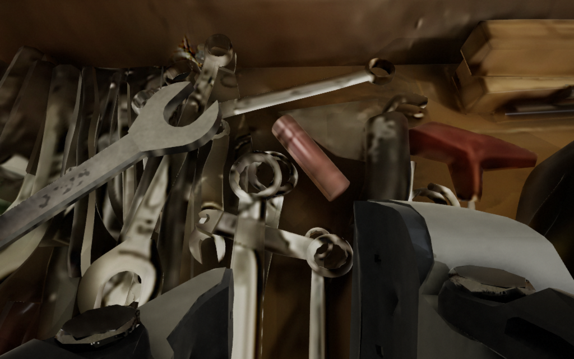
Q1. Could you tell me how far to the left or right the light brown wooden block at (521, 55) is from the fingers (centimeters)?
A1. Looks like 16cm to the right.

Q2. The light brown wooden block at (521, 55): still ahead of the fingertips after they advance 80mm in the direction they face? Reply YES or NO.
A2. YES

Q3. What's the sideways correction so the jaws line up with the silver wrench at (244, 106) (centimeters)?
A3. 3cm to the left, more or less.

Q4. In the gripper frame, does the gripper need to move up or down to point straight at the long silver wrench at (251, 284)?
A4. Shift down.

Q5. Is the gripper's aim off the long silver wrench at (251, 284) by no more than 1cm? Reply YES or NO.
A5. NO

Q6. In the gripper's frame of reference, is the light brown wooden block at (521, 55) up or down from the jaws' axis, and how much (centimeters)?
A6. Go 11cm up.

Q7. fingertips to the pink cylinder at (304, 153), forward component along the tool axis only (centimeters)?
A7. That'd be 11cm.

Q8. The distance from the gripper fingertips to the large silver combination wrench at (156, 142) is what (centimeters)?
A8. Estimated at 13cm.

